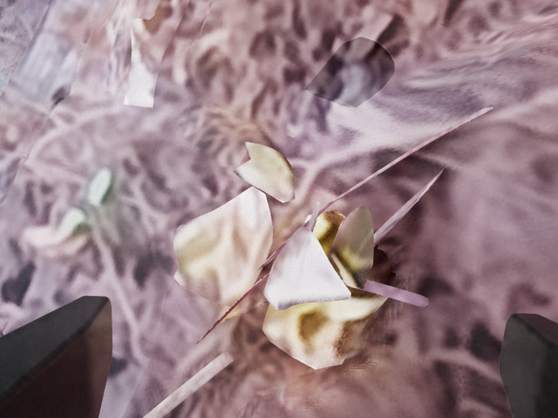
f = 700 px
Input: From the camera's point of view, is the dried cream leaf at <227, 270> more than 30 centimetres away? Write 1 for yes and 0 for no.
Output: 0
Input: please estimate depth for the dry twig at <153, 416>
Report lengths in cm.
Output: The camera is 19.0 centimetres from the dry twig at <153, 416>.
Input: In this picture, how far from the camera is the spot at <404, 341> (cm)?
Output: Somewhere near 16.2 centimetres.
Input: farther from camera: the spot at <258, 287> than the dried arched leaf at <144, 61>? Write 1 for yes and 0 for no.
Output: 0
